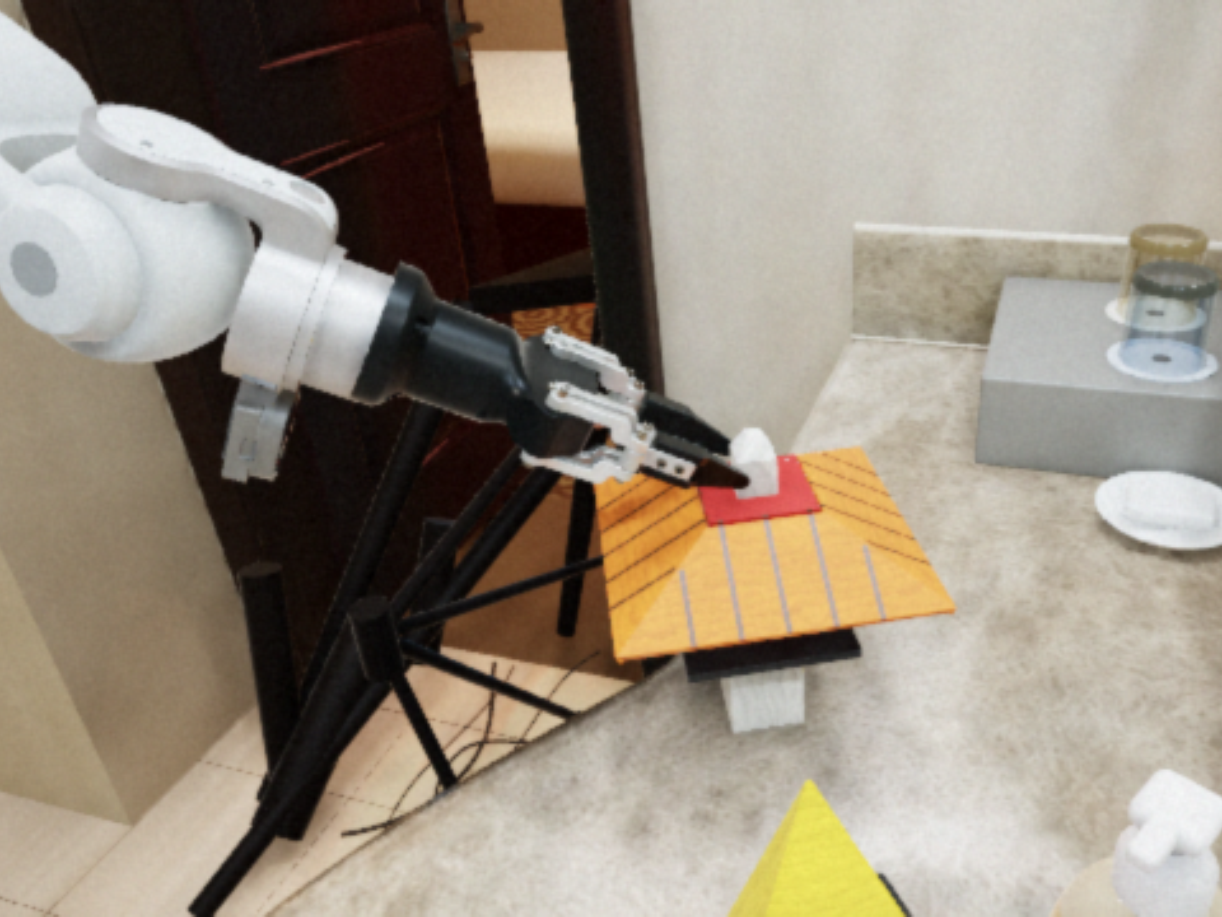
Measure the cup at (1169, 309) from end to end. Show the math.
Physical size ≈ 9.6 cm
Endpoints: (1159, 374), (1178, 262)
Apparent size = √((1178 - 1159)² + (374 - 262)²) = 114 px
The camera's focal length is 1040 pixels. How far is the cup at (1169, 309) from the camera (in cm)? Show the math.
Depth = focal length · physical size / apparent size = 1040 · 9.6 / 114 = 87.6 cm
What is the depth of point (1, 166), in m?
0.420
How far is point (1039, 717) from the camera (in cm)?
64.4
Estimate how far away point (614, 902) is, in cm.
54.1
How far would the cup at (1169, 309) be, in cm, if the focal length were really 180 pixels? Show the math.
Depth = focal length · physical size / apparent size = 180 · 9.6 / 114 = 15.2 cm
